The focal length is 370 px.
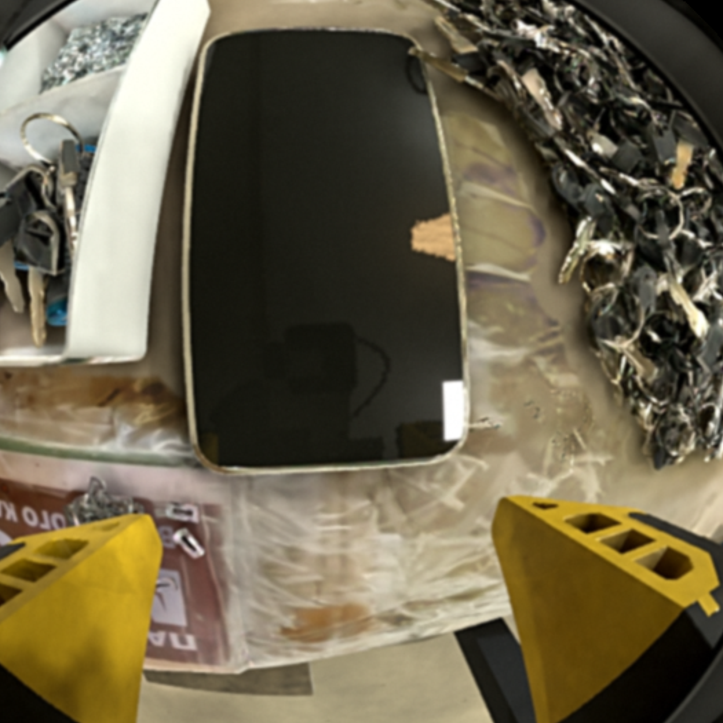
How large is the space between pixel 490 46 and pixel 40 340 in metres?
0.22

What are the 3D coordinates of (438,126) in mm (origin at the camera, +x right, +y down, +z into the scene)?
(30, -85, 115)

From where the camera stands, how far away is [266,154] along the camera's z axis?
0.349ft

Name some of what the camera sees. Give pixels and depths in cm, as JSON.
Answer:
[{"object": "black rounded rectangular block", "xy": [336, 271], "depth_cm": 10.9}]

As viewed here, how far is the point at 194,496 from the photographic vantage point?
0.356 ft

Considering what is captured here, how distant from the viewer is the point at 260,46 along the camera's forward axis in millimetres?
106

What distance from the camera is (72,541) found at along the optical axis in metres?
0.06

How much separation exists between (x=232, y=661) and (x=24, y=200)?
0.21m

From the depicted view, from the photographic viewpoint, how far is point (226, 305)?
104 mm

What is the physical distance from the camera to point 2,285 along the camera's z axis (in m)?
0.10

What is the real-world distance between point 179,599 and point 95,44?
10.11 inches

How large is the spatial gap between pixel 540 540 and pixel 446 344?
0.210 ft

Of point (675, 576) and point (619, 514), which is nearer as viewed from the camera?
point (675, 576)

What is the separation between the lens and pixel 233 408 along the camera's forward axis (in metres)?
0.10

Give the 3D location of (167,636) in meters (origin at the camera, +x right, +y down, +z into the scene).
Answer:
(-0.080, 0.116, 0.111)

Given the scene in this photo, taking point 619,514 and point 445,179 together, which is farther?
point 445,179

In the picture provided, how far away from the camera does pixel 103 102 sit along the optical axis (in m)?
0.08

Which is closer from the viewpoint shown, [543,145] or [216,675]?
[543,145]
